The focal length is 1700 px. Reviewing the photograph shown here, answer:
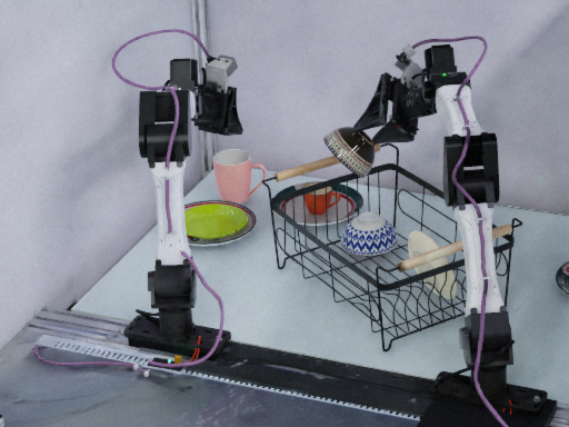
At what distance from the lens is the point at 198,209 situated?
367.6 centimetres

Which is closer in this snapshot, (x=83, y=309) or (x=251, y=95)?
(x=83, y=309)

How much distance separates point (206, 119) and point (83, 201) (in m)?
0.299

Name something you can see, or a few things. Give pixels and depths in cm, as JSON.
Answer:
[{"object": "black dish rack", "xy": [299, 171], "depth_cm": 342.8}, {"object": "pink mug", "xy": [228, 171], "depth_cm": 368.4}, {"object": "bright green plate", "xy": [198, 224], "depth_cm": 363.8}, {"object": "bowl", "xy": [343, 141], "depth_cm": 330.1}]

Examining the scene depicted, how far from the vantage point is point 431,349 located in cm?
317.7

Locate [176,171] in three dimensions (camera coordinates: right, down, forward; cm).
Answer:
(-19.8, -7.6, 310.5)

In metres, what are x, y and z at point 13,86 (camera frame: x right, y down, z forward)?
(-0.498, -0.234, 3.135)

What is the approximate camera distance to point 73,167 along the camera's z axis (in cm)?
339.2

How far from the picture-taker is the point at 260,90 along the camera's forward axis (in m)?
3.835

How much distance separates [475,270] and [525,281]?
45.9cm

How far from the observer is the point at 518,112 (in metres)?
3.614

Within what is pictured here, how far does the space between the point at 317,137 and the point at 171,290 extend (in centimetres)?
79.9

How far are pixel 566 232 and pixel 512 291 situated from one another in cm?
27.7

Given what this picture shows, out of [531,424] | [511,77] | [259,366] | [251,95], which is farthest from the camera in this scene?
[251,95]

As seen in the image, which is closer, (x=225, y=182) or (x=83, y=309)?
(x=83, y=309)

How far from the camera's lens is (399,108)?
327.2cm

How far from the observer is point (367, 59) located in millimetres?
3695

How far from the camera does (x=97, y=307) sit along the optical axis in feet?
11.025
